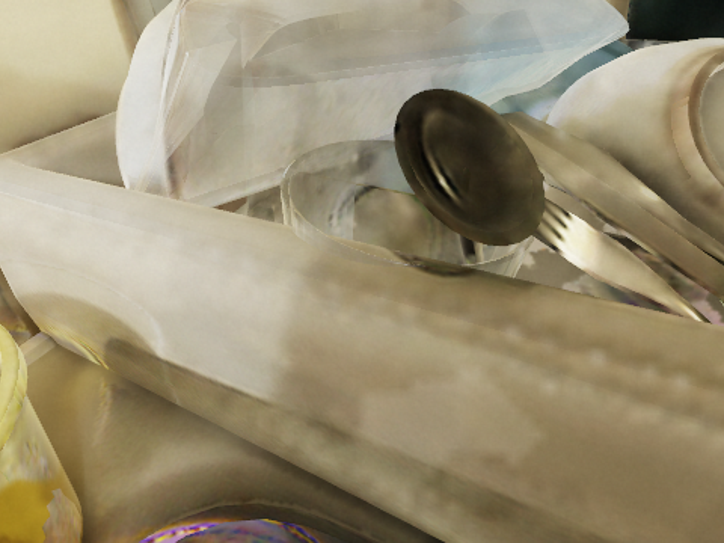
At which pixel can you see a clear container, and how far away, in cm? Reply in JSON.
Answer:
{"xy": [314, 190], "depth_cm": 18.7}

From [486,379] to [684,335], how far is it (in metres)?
0.044

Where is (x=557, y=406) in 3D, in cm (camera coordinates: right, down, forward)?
(4.6, 3.2, 11.5)

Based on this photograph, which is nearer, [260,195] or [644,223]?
[644,223]

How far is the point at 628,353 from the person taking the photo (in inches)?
4.04

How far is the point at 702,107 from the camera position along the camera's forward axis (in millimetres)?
162

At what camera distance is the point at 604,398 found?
0.351ft

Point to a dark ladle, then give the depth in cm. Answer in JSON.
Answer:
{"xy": [462, 133], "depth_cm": 11.9}

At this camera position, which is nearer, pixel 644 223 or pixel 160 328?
pixel 644 223

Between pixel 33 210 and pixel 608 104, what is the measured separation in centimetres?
21.8

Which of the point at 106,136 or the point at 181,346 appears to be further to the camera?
the point at 106,136

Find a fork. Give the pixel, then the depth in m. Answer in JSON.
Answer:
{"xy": [560, 239], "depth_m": 0.126}

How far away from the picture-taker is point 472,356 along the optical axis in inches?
4.73

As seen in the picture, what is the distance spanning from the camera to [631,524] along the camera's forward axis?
121 millimetres

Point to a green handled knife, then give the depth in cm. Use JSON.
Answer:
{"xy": [607, 202], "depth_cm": 13.5}

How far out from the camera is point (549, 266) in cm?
17.6

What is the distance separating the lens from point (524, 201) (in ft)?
0.356

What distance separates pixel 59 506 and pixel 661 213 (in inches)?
8.38

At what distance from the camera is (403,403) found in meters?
0.142

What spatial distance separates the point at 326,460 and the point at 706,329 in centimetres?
13.1

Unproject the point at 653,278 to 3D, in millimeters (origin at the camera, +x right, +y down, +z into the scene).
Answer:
(76, 2, 127)
